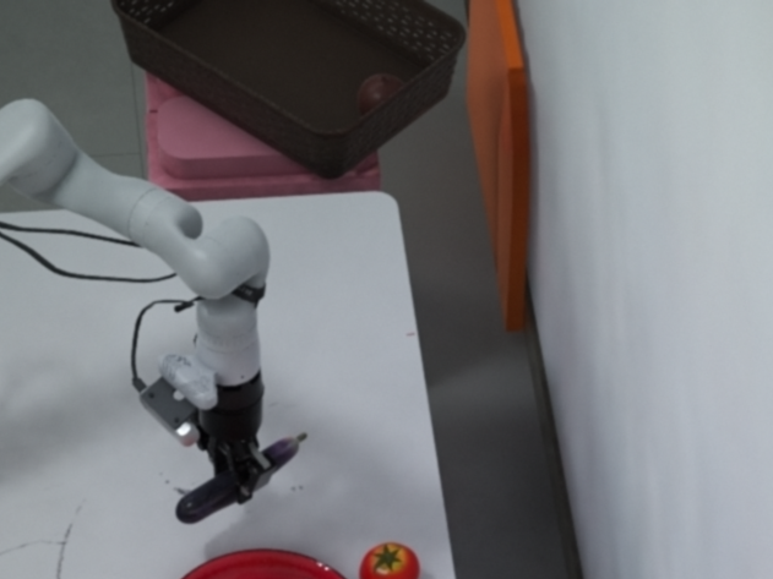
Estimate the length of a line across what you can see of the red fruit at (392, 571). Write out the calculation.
Actual span ≈ 7.3 cm
Endpoints: (358, 571), (419, 571)
Span in pixels = 419 - 358 = 61 px
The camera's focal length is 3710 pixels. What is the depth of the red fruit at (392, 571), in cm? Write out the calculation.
Distance = focal length × actual span / span in pixels = 3710 × 7.3 / 61 = 444.0 cm
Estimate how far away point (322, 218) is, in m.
4.884
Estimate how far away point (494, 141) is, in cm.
555.7
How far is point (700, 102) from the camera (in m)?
3.922
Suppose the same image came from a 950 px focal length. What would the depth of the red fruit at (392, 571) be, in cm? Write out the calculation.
Distance = focal length × actual span / span in pixels = 950 × 7.3 / 61 = 113.7 cm
